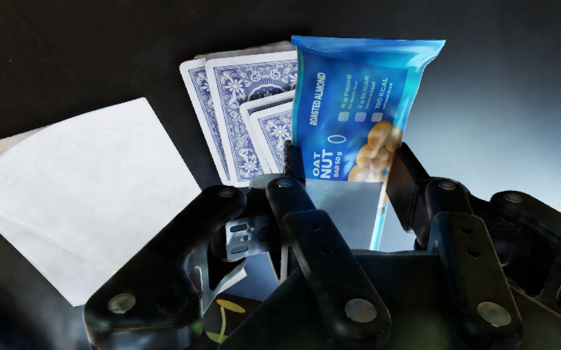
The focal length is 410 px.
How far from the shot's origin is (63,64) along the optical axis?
221 mm

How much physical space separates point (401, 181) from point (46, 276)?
0.308 m

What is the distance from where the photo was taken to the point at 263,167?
0.253 meters

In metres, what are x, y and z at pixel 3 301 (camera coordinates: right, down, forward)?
(-0.245, 0.112, 0.359)

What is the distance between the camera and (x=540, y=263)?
4.87 inches

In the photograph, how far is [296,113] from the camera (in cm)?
15.0

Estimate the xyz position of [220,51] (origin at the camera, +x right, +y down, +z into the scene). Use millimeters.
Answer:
(-32, -66, 217)

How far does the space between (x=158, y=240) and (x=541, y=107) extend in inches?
9.30

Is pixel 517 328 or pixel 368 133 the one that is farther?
pixel 368 133

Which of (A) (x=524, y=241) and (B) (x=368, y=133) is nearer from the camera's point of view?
(A) (x=524, y=241)

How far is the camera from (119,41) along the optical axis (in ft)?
0.700

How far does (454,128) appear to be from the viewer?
0.812 ft

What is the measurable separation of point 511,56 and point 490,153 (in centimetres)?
6.5

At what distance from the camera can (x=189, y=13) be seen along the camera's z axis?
8.05 inches

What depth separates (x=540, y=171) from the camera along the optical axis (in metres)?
0.269

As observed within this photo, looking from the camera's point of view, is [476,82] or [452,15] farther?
[476,82]

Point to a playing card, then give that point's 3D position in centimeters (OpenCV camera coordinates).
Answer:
(239, 83), at (-2.2, -5.0, 22.0)

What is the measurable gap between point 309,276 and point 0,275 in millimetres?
350
